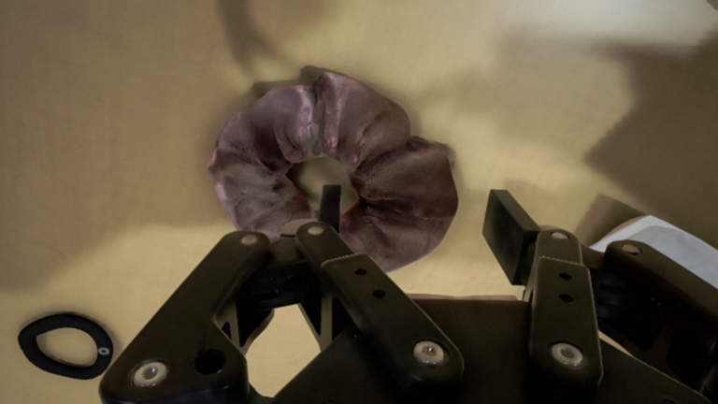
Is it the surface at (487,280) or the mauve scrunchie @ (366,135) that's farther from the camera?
Of the pair the surface at (487,280) and the mauve scrunchie @ (366,135), the one farther out is the surface at (487,280).
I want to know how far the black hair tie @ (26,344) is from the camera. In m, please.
From the lens, the black hair tie @ (26,344) is about 0.234 metres away.
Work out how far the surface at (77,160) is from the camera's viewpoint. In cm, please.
The surface at (77,160) has a depth from the camera of 18.3 centimetres.
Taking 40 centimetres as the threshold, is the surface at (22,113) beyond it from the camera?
Nope
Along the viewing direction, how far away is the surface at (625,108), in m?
The estimated depth of the surface at (625,108) from the camera is 0.178 metres.
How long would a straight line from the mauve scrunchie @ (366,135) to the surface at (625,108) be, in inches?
The segment joining the mauve scrunchie @ (366,135) and the surface at (625,108) has a length of 4.4 inches.
